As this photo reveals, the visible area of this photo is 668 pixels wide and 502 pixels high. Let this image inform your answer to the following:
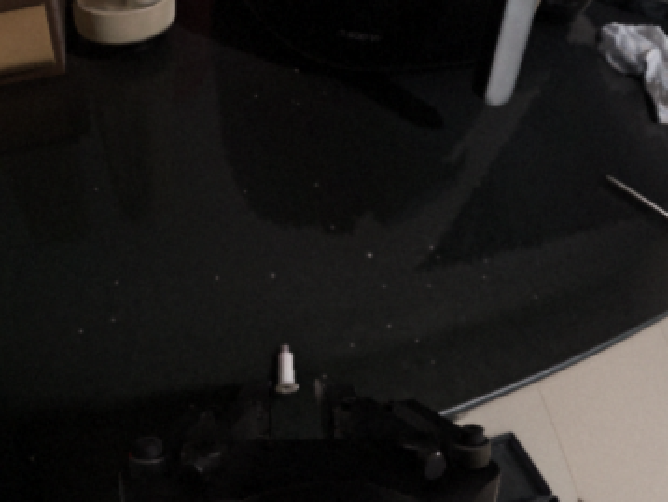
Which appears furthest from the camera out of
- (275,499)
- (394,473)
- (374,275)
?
(374,275)

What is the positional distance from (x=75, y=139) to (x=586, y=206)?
36.9 cm

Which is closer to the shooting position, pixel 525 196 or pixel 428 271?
pixel 428 271

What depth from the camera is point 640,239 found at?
14.46 inches

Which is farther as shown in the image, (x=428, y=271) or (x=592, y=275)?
(x=592, y=275)

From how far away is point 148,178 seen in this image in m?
0.29

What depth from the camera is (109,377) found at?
0.23m

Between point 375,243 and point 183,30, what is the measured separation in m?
0.23

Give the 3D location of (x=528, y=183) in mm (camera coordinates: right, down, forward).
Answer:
(146, -48, 364)

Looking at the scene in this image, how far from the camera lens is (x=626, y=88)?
19.39 inches

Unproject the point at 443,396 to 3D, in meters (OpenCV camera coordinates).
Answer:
(0.059, 0.076, 0.262)

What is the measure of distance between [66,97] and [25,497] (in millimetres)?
257

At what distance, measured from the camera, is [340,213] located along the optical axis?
30.8cm

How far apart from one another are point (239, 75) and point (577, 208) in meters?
0.27

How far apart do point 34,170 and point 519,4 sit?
318 mm

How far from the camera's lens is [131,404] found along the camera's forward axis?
0.727 ft

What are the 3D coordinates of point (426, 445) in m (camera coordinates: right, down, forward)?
(0.023, 0.046, 0.117)

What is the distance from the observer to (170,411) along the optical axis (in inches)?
8.85

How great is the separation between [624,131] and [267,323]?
39.7cm

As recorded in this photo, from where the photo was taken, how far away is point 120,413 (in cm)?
21.8

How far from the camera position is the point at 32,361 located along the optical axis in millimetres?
218

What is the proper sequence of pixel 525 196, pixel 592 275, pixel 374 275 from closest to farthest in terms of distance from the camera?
pixel 374 275 < pixel 592 275 < pixel 525 196

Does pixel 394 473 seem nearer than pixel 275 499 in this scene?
No
